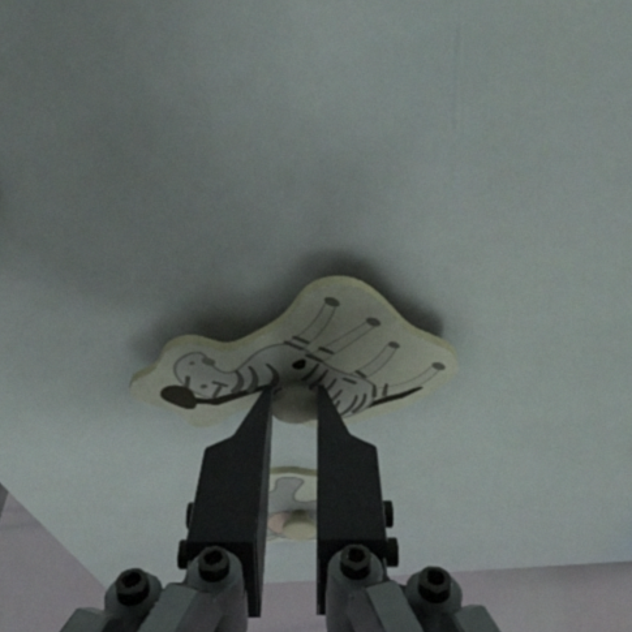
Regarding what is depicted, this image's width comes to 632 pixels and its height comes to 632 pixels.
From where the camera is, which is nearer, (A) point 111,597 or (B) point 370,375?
(A) point 111,597

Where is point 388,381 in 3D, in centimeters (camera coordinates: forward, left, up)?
(18.1, -1.9, -1.7)

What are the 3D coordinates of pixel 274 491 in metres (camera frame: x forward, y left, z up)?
(0.251, 0.015, -0.063)

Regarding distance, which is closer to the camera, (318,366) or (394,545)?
(394,545)

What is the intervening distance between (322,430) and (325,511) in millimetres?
26

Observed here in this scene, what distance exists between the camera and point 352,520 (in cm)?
12.9

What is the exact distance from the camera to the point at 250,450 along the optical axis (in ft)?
0.480

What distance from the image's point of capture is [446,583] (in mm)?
112

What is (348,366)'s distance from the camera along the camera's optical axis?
0.176 meters

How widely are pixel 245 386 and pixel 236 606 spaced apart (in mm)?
71

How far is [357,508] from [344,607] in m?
0.020

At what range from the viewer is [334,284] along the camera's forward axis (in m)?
0.154

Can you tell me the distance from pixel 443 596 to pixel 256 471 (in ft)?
0.149

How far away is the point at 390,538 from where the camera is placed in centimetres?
13.5

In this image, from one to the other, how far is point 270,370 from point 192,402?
0.084 ft

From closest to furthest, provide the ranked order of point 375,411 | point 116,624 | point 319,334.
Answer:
point 116,624
point 319,334
point 375,411

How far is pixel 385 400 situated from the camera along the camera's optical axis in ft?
0.615

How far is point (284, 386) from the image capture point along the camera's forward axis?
180mm

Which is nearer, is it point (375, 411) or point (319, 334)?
point (319, 334)

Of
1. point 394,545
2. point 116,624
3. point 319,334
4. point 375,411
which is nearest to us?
point 116,624

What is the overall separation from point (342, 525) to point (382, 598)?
2.4 cm

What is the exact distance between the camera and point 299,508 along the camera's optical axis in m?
0.261

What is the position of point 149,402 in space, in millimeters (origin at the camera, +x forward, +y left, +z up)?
(187, 45, -23)
